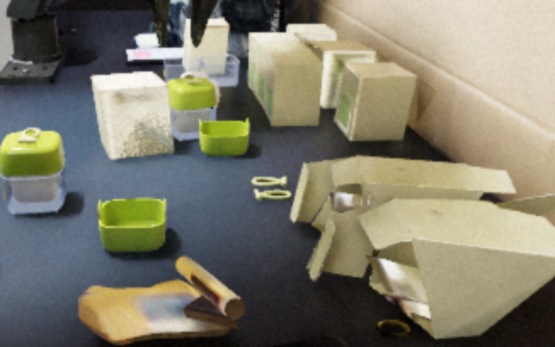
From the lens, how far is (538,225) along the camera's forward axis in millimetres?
373

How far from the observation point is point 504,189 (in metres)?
0.411

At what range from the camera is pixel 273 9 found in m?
0.926

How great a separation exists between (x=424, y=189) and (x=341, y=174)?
0.055 m

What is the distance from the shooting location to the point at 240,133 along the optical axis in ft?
1.943

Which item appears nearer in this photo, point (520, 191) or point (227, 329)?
point (227, 329)

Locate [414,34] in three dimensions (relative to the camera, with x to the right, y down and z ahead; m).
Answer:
(0.139, -0.144, 0.651)

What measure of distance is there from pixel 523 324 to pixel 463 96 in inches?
9.50

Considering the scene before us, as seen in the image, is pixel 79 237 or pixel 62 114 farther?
pixel 62 114

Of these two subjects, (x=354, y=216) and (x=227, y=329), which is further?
(x=354, y=216)

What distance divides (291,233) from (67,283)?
0.162 m

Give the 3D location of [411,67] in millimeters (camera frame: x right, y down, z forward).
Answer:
(137, -112, 659)

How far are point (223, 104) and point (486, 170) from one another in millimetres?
345

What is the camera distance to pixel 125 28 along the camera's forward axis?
1098 millimetres

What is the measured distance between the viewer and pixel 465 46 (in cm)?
54.9

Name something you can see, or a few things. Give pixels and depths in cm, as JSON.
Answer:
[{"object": "empty cream box", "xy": [463, 254], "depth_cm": 33.9}]

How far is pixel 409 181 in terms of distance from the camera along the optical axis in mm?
413

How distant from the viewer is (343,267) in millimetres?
386
